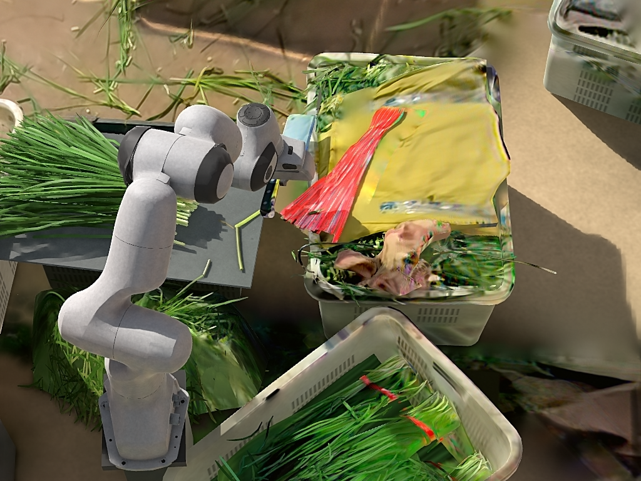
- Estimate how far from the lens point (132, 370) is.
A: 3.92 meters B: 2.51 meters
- B
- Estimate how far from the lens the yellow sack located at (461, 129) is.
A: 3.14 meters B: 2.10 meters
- A
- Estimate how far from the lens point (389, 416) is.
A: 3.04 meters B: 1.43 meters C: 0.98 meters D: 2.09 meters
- A
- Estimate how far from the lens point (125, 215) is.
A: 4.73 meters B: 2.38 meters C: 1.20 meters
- B
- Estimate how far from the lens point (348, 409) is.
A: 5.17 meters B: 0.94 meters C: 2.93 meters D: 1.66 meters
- C
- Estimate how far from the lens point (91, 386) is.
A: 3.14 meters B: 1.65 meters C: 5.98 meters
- A
